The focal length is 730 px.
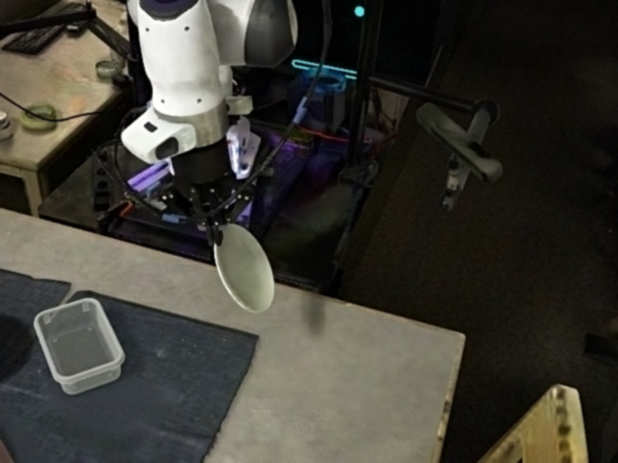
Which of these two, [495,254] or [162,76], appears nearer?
[162,76]

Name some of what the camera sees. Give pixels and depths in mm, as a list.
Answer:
- small round container (104, 67): 2518 mm
- clear food tub (85, 356): 1142 mm
- white plate (256, 273): 1101 mm

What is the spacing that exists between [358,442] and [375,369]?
14.1cm

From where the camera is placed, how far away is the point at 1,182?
272.5cm

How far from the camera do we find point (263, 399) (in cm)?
110.6

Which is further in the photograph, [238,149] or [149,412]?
[238,149]

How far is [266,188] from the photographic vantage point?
60.83 inches

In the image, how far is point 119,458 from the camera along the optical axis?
100.8 cm

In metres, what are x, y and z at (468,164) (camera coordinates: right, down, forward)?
(0.236, -0.099, 1.082)

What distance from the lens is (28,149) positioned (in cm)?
214.8

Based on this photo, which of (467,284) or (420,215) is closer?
(467,284)

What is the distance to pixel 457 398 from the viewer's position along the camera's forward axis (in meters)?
2.09

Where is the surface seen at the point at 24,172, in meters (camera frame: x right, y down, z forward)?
(-0.836, -0.175, 2.151)

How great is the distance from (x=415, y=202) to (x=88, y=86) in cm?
126.4

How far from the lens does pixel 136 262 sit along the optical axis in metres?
1.32

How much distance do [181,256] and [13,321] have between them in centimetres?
33.0

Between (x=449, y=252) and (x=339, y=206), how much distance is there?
115.3cm

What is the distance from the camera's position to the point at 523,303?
241.6cm
